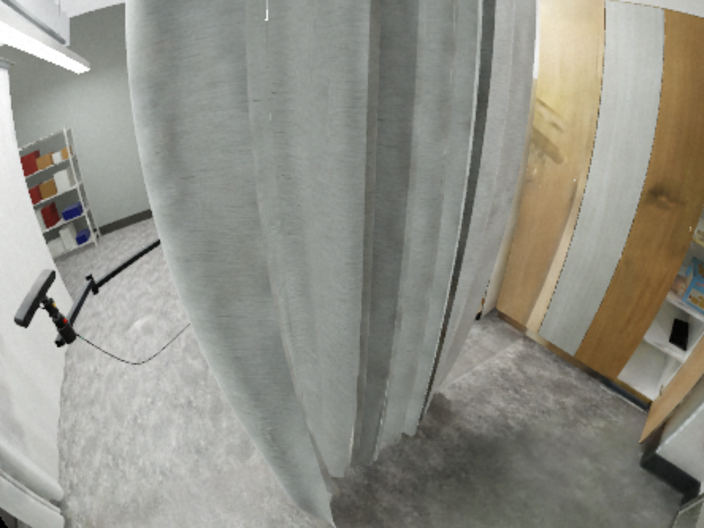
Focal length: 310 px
Measure the grey curtain seen at <382, 111> to the spot at <531, 32>, straight line. Reply in plain English.
About 74.3 centimeters.
Need depth of the spot at <647, 290> from the camera. Reply in plain English.
I'd estimate 108.6 centimeters.
What depth would a depth sensor at the camera report for the light gray door panel seen at <625, 51>? Reply in plain English.
About 78.5 centimeters.
does the camera sit more than 60 centimeters from the grey curtain seen at <382, 111>
No.
Say whether the open pantry door seen at <701, 376> is located less than 50 centimeters from the camera that shot this.
No.
From where this photo was taken, how far away is the spot at <531, 32>? Reply in plain English.
About 68.5 centimeters from the camera.
